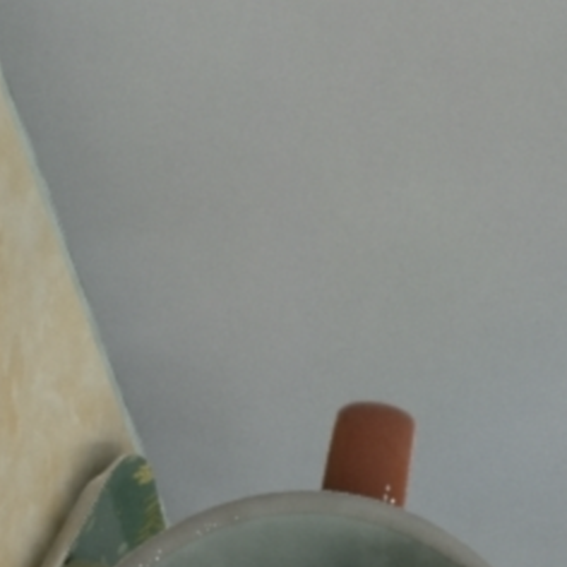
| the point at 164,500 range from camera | 0.820 m |
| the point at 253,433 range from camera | 0.728 m |
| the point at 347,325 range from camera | 0.626 m |
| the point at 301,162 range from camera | 0.546 m |
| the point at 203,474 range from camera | 0.780 m |
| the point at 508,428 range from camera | 0.655 m |
